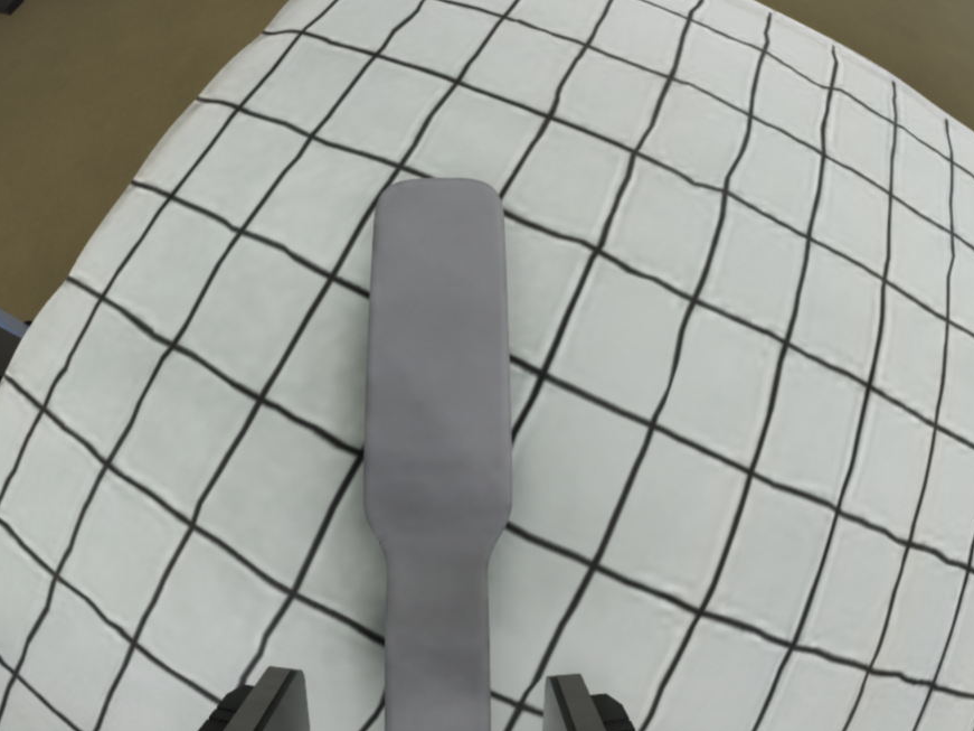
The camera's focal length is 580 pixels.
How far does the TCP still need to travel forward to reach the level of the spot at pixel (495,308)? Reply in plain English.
For the fingertips to be even with the spot at pixel (495,308), the arm must advance 0.042 m.
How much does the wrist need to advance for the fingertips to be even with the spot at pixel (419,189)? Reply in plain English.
Looking down the gripper's axis, the fingertips are behind the spot at pixel (419,189) by 0.052 m.
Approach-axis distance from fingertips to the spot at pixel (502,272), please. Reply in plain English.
Ignoring sideways offset, the spot at pixel (502,272) is ahead of the fingertips along the approach axis by 0.045 m.
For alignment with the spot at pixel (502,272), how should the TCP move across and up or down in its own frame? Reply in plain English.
Aligning the claw with the spot at pixel (502,272) in the end effector's frame takes 0.019 m right and 0.100 m up.
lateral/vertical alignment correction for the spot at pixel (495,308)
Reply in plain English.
For the TCP to aim directly at the spot at pixel (495,308), the required in-plane correction is 0.017 m right and 0.090 m up.
